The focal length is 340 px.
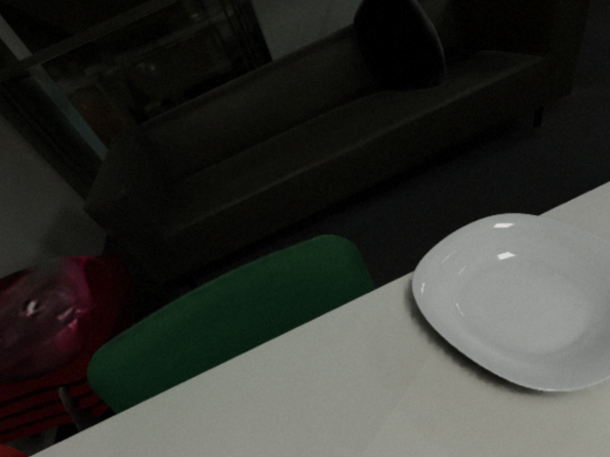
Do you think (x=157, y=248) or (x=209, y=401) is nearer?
(x=209, y=401)

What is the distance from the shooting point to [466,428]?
12.74 inches

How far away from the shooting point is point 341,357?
1.365 ft

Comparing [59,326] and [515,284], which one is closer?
[515,284]

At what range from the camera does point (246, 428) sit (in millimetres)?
388

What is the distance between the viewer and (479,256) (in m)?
0.443

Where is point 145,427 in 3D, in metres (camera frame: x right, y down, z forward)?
(-0.209, 0.260, 0.429)

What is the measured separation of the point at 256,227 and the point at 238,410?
1.142m

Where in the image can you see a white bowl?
(543, 320)

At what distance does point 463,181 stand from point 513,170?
0.217 metres

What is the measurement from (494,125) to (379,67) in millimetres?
619

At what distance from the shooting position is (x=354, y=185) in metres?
1.552

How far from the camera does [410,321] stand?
422 mm

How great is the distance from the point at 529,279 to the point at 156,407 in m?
0.506

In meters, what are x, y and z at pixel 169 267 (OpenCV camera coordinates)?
(-0.610, 0.178, 1.495)

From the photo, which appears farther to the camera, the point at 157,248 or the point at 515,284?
the point at 157,248

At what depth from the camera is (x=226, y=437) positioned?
1.276 feet

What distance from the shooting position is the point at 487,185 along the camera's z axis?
158.2 cm
